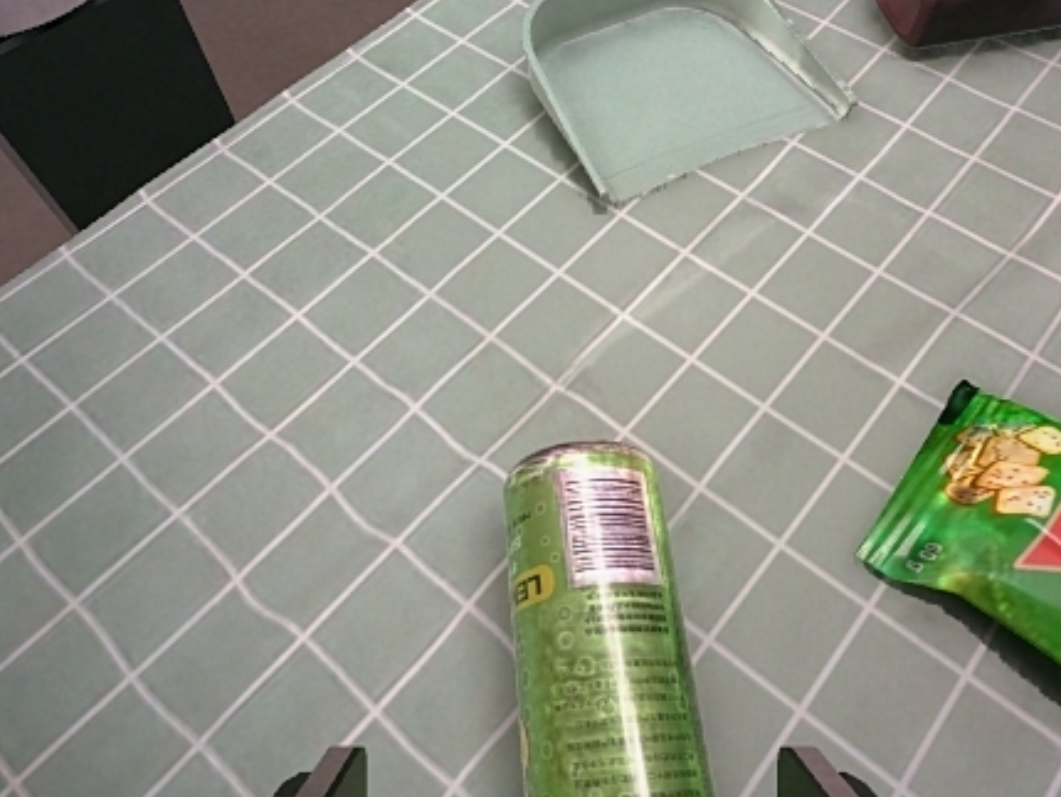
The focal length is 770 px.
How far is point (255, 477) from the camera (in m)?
0.317
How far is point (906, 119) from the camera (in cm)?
40.8
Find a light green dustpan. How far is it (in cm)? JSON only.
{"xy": [645, 109], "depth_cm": 41.2}
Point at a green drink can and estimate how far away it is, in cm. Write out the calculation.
Position in the image: (583, 583)
Opposite edges: (515, 664), (690, 651)
Apparent size = √((690 − 515)² + (664 − 651)²) = 175 px
Actual size ≈ 5.4 cm
Distance = focal length × actual size / apparent size = 770 × 5.4 / 175 = 23.8 cm
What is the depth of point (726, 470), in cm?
31.4
